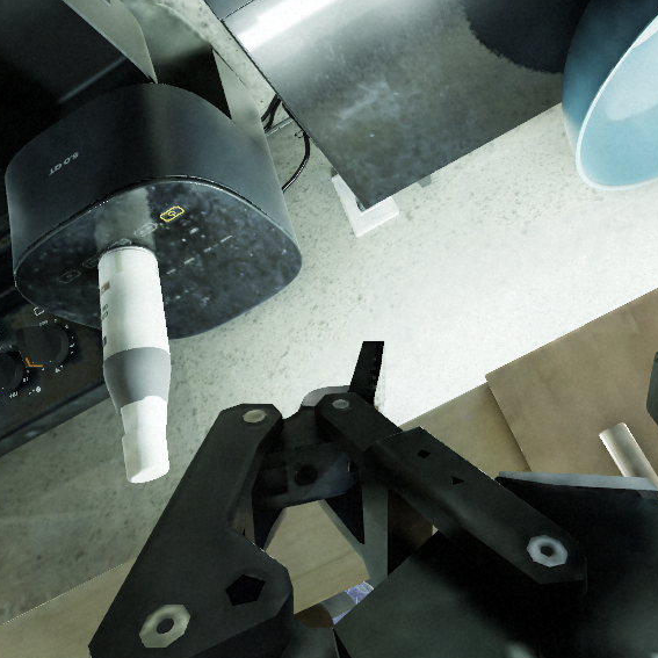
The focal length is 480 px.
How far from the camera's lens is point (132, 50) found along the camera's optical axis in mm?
506

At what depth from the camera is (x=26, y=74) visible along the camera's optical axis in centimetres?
60.8

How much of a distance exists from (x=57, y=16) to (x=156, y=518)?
2.009 feet

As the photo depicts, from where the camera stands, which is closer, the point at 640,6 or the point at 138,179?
the point at 640,6

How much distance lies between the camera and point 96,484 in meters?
0.77

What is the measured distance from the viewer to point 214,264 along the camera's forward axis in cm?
58.1

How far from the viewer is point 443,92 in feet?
1.50

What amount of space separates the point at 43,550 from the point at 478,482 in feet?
2.77

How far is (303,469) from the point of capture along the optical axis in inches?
4.65

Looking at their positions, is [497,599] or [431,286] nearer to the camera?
[497,599]

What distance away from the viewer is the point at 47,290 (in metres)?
0.55

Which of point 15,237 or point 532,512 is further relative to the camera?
point 15,237

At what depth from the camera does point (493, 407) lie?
0.870 feet

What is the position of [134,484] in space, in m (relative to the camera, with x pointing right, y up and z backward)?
(-0.248, -0.200, -0.735)

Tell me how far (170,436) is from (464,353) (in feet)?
1.40

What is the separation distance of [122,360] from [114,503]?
0.36 m

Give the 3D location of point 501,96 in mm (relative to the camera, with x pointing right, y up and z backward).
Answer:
(195, 261, -480)
